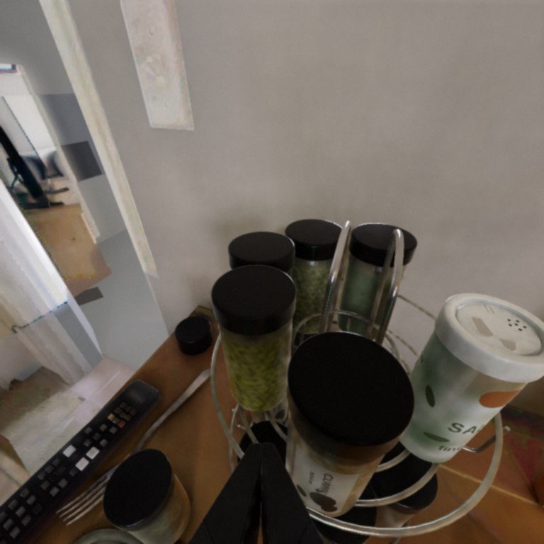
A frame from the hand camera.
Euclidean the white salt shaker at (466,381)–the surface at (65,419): 1.554 m
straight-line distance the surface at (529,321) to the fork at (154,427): 0.335 m
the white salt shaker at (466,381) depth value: 0.110 m
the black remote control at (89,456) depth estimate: 0.255 m
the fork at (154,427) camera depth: 0.288 m
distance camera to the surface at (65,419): 1.143 m
